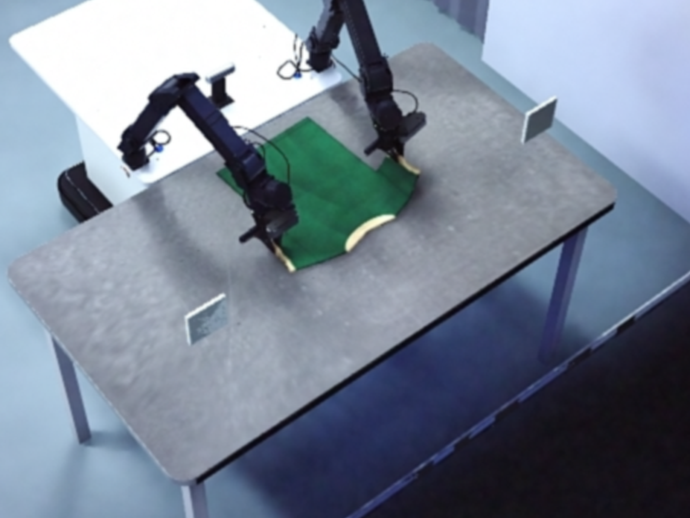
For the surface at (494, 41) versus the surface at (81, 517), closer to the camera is the surface at (81, 517).
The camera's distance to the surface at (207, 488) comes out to 3.61 metres.
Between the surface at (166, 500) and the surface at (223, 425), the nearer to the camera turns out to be the surface at (223, 425).
